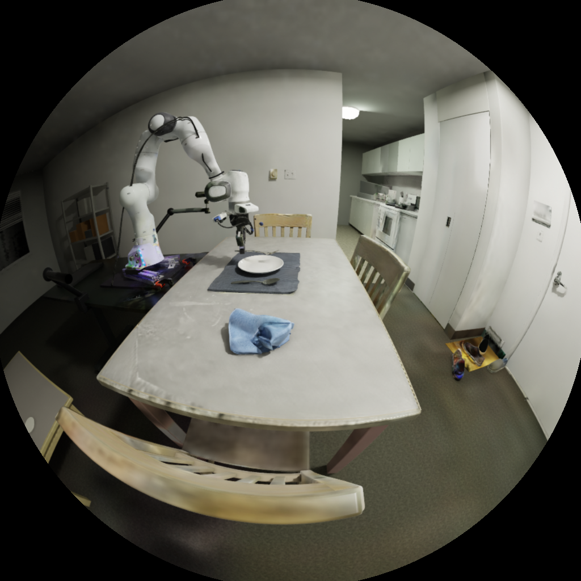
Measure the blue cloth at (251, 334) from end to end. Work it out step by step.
Physical size ≈ 14.5 cm
Edge pixels: (228, 329), (286, 342)
Size in the image = sqrt((286 - 228)^2 + (342 - 329)^2) = 59 px
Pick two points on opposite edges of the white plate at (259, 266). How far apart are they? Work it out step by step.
Physical size ≈ 19.3 cm
Edge pixels: (237, 264), (283, 264)
Size in the image = 283 - 237 = 46 px
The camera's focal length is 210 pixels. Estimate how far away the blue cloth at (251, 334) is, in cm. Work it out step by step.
Distance from the camera = focal length * physical size / size in the image = 210 * 14.5 / 59 = 51.6 cm
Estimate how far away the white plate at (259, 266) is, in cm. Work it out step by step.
Distance from the camera = focal length * physical size / size in the image = 210 * 19.3 / 46 = 88.1 cm
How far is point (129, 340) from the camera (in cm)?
45.1
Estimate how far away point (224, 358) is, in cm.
44.1
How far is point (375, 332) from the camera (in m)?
0.528
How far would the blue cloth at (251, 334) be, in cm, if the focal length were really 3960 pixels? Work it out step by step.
Distance from the camera = focal length * physical size / size in the image = 3960 * 14.5 / 59 = 973.2 cm
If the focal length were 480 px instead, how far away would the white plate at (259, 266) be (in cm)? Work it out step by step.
Distance from the camera = focal length * physical size / size in the image = 480 * 19.3 / 46 = 201.4 cm
